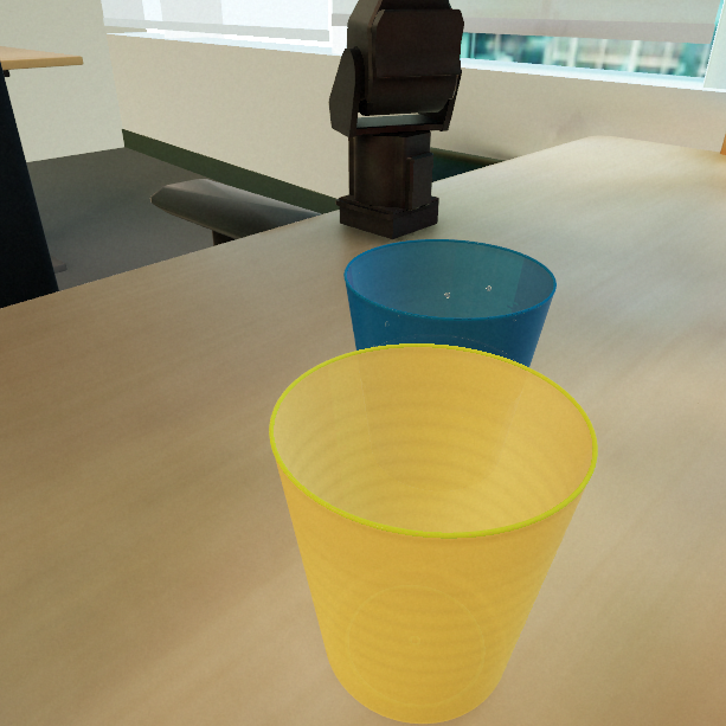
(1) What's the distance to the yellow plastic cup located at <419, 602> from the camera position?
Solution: 13.2 cm, roughly.
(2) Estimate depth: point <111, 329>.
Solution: Its depth is about 37.4 cm.
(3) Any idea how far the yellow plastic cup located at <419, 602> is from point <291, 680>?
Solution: It comes to 7.2 cm.
